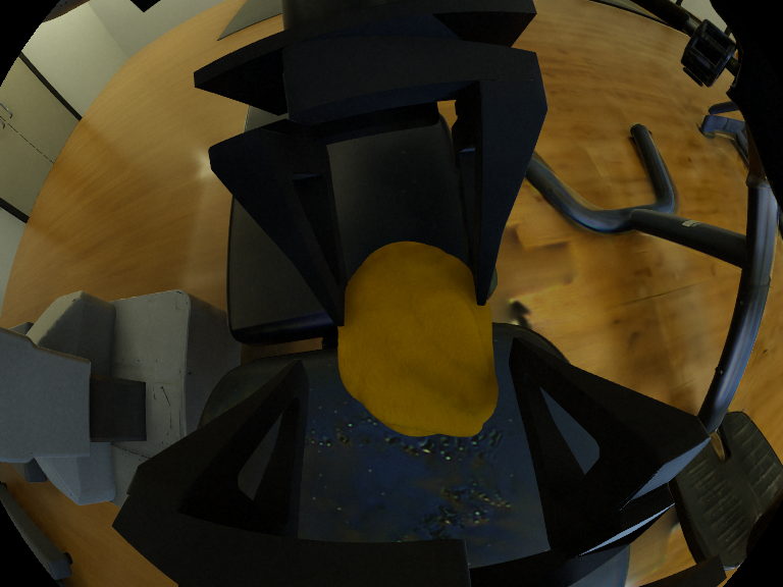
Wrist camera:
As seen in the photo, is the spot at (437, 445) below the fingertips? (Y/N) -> Y
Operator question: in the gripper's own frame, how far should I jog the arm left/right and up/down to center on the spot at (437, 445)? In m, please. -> right by 0.027 m, then down by 0.110 m
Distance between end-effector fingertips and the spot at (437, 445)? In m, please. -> 0.117 m
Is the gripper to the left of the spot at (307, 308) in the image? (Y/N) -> N
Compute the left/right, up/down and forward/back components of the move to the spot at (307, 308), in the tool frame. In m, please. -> left by 0.070 m, then down by 0.048 m, then forward by 0.110 m
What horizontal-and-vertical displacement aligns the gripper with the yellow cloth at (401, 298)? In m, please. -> left by 0.002 m, then up by 0.021 m
